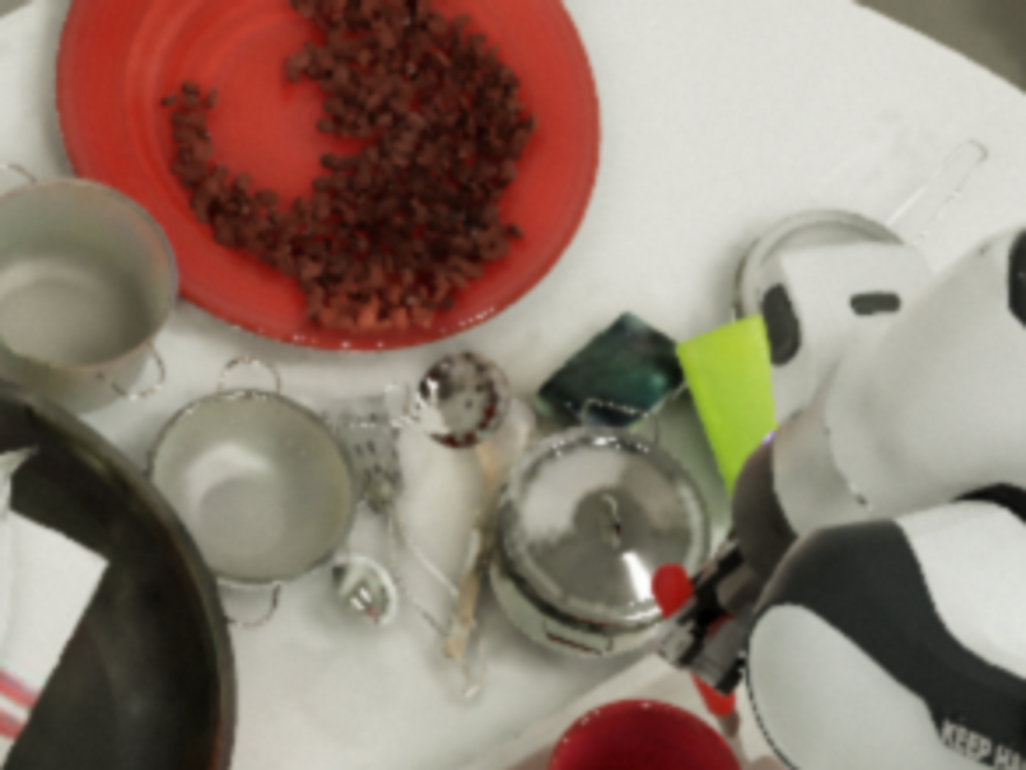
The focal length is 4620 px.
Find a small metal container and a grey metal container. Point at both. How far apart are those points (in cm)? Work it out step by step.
Small metal container: pixel (246, 446), depth ≈ 209.8 cm
Grey metal container: pixel (64, 267), depth ≈ 212.9 cm
Offset in the image plane ≈ 11.9 cm
Depth offset = 212.9 - 209.8 = 3.1 cm
Distance = √(offset in the image plane² + depth offset²) = √(11.9² + 3.1²) = 12.3 cm
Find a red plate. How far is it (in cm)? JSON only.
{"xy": [131, 64], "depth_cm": 216.5}
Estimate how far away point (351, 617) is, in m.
2.090
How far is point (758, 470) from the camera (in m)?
1.727
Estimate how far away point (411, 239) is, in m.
2.163
